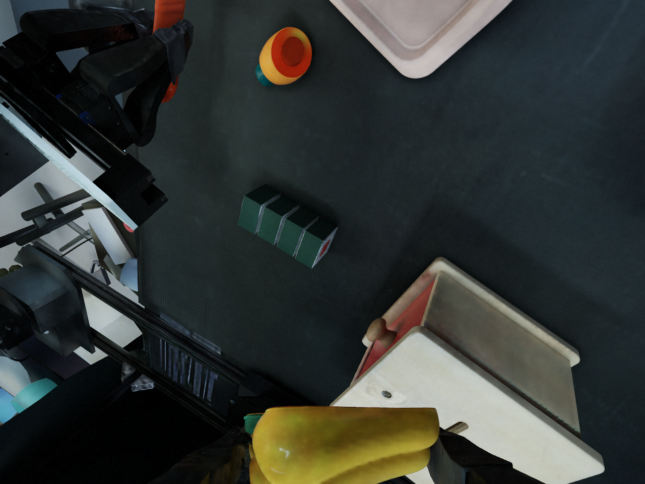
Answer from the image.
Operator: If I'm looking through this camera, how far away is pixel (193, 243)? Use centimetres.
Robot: 47.6 cm
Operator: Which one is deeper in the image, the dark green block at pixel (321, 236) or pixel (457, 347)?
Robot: the dark green block at pixel (321, 236)
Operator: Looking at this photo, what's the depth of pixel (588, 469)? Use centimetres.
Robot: 23.3 cm
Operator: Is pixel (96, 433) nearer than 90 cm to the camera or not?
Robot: yes
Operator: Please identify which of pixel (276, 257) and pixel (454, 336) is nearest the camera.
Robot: pixel (454, 336)
